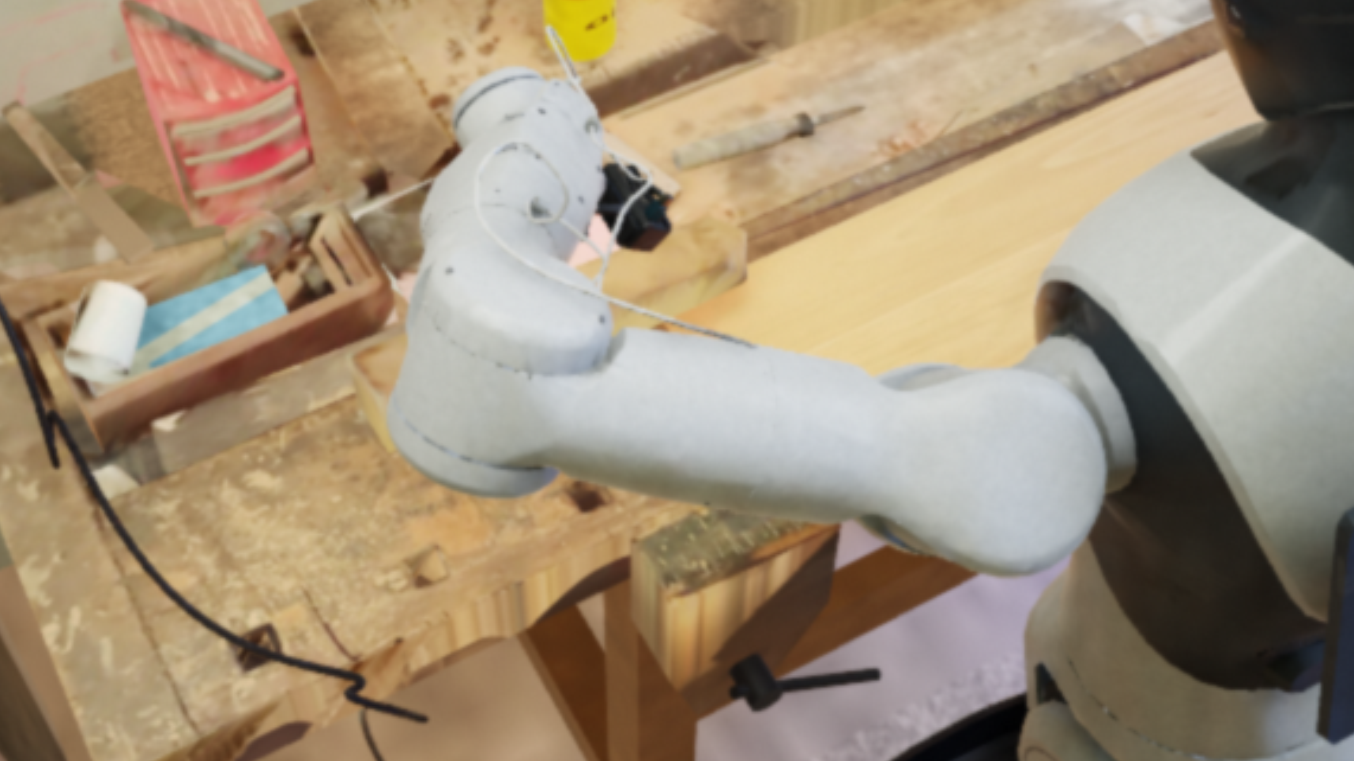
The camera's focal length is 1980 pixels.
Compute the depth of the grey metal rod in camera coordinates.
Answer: 165 cm
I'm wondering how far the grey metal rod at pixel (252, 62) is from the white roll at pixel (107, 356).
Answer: 27 cm
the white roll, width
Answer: 5 cm
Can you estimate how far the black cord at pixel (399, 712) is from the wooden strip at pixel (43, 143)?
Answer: 64 cm
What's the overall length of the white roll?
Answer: 8 cm
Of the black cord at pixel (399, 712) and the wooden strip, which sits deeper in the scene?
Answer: the wooden strip
